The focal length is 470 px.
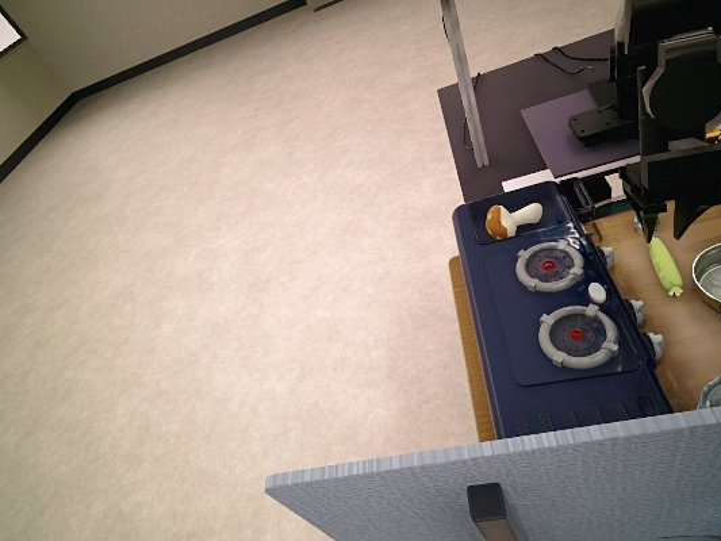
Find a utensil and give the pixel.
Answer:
(670, 272)

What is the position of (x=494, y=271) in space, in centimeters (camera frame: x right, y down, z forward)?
(17.9, 0.1, 61.8)

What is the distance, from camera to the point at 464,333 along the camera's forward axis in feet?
2.06

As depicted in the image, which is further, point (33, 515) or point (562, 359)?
point (33, 515)

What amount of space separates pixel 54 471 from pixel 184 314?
0.71 metres

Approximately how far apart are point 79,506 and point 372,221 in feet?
4.77

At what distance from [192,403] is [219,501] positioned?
402 millimetres

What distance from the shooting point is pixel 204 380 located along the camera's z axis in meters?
1.71

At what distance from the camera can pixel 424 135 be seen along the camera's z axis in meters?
2.29

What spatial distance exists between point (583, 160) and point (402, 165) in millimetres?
1470

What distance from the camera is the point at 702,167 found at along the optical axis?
39.3cm

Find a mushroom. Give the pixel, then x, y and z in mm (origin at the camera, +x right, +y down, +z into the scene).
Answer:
(501, 227), at (202, -61, 665)

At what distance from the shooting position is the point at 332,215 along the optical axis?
2122mm

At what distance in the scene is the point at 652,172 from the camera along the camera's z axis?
0.41 meters

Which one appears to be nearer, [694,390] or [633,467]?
[633,467]

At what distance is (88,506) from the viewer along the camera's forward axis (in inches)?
59.96

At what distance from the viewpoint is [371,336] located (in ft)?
5.15

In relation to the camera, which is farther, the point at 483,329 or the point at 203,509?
the point at 203,509

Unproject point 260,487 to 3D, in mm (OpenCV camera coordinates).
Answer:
(-288, 625, 1344)
